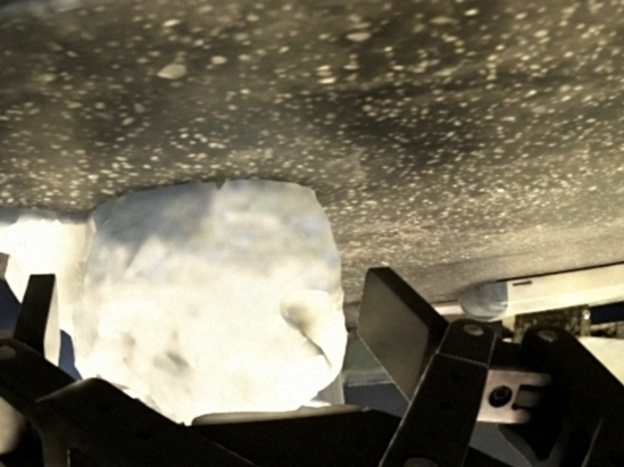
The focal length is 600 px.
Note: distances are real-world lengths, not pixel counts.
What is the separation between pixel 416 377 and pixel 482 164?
67 mm

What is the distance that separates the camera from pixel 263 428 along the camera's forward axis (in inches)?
3.82

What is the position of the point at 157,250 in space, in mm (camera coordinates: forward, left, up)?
(153, 40, -5)

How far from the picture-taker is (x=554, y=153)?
172 mm

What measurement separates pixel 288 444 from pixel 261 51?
66mm

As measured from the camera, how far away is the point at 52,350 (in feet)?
0.420

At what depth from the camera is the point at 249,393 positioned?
16.3 cm

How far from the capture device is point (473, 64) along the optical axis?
11.4 centimetres

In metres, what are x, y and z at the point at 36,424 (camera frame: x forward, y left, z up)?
(0.087, 0.043, -0.032)

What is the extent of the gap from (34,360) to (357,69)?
0.081 meters

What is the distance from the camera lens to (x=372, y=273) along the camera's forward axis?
0.550 feet

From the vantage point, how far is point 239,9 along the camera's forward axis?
88 millimetres

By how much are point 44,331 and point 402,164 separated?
0.104 metres

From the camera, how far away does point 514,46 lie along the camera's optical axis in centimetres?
10.9

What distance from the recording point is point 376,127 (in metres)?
0.140

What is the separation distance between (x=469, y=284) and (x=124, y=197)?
31.8 cm

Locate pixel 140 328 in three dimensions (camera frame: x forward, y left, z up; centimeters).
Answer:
(16.3, 4.8, -2.7)
